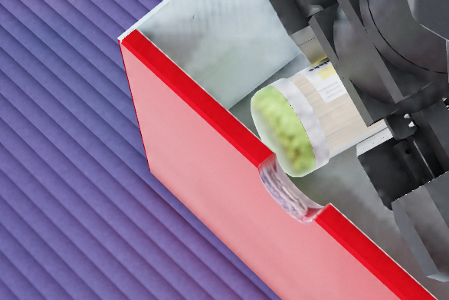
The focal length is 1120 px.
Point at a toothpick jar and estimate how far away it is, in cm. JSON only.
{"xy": [293, 152], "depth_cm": 50.4}
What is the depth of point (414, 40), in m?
0.369
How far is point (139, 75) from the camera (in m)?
0.467
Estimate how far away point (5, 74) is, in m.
0.579
